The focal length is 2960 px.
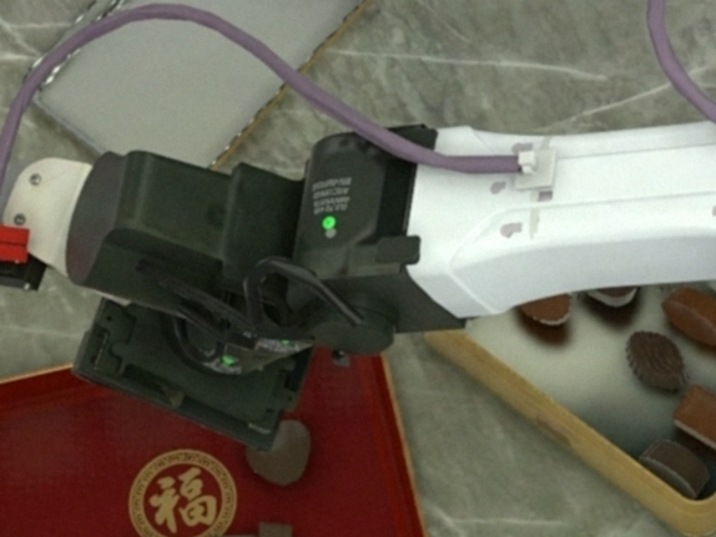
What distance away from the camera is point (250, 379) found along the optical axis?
1335 mm

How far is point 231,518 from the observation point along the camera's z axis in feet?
4.977

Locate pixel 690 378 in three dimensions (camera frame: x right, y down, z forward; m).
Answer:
(0.171, 0.056, 1.523)

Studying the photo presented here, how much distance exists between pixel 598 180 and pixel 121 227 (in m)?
0.200

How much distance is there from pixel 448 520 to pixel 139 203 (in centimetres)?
37.3

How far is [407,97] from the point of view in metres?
1.607

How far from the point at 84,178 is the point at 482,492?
0.317 m

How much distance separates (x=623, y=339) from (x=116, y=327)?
0.326 meters

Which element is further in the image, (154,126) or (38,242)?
(154,126)

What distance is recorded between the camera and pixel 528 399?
149.5 centimetres

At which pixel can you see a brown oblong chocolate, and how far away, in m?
(690, 314), 1.520 m

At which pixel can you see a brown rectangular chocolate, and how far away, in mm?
(699,413), 1503 mm

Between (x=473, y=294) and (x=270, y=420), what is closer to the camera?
(x=473, y=294)

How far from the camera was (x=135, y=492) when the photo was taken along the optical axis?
5.012ft

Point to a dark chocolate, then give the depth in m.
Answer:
(653, 348), 1.516 m

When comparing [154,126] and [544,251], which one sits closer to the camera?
[544,251]

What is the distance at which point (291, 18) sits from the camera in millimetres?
1632

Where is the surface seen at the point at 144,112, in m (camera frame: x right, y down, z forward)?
(-0.117, -0.085, 1.618)

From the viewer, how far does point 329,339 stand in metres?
1.195

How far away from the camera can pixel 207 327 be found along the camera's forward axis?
1220 millimetres
